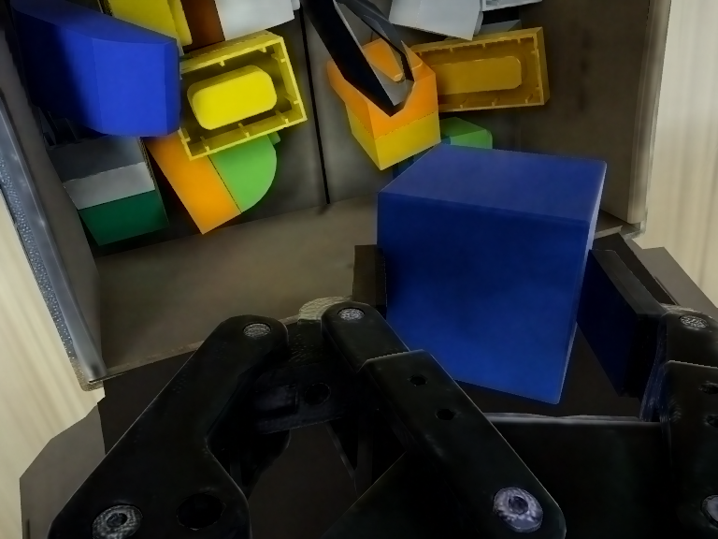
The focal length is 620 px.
From the camera, how far is the blue curved brick near (x=144, y=94)? [inches] -> Measured from the camera, the blue curved brick near (x=144, y=94) is 7.9 inches away.
Let me know the depth of point (x=306, y=352). [inches] -> The depth of point (x=306, y=352) is 4.8 inches.
What's the camera depth reading for point (x=682, y=32)? [inches] -> Measured from the camera, point (x=682, y=32) is 14.1 inches away.
the depth at point (x=90, y=179)? [inches] -> The distance from the camera to point (x=90, y=179) is 9.4 inches.
